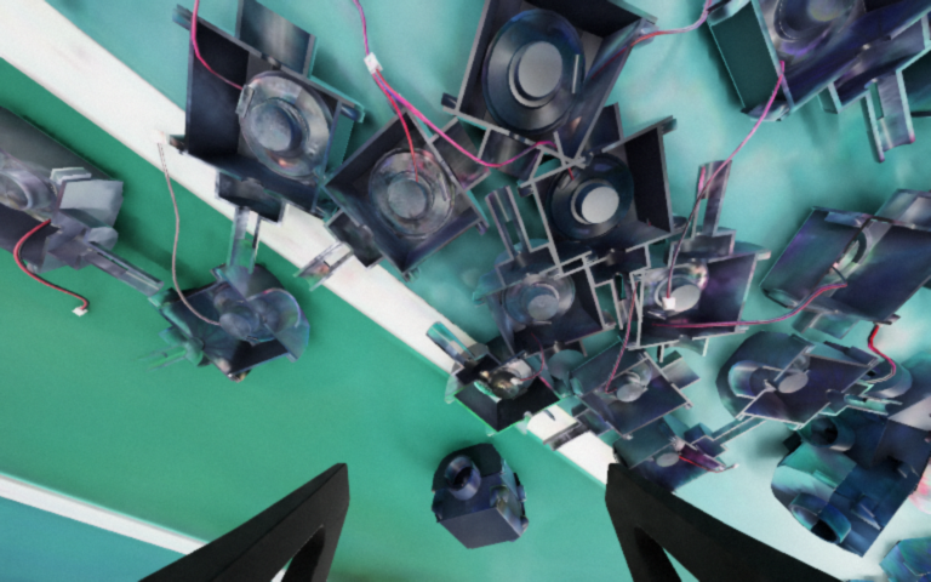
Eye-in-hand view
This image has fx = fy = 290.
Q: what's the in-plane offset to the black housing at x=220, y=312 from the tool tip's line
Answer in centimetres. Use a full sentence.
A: The planar move that aligns the end effector with the black housing at x=220, y=312 is 16.8 centimeters left and 2.4 centimeters up.
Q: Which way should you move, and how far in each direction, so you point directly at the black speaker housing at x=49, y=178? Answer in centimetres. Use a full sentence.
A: Lining up the fingers on the black speaker housing at x=49, y=178 means moving them 20.1 centimeters left and 10.0 centimeters up.
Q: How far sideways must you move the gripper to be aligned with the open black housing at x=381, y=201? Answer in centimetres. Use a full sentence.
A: The lateral move that lines the hand up with the open black housing at x=381, y=201 is 5.0 centimeters left.
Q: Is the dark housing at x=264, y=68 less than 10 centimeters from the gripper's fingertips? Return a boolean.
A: False
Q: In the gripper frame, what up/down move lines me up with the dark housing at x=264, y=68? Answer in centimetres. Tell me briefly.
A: Go 15.3 centimeters up.
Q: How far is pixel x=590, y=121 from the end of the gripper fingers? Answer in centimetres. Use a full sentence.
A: Distance from the claw tips to pixel x=590, y=121 is estimated at 14.5 centimeters.
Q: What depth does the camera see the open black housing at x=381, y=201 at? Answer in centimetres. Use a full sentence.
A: From where the picture was taken, the open black housing at x=381, y=201 is about 15.8 centimeters away.
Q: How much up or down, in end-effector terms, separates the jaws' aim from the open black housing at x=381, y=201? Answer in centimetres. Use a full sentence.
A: In the gripper's own frame, the open black housing at x=381, y=201's up/down displacement from the approach line is 9.3 centimeters up.
